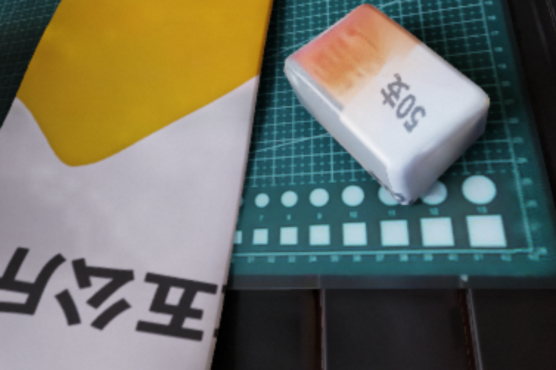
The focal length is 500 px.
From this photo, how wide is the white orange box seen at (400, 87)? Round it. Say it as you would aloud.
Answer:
six centimetres
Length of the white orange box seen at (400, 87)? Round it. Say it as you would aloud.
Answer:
eight centimetres
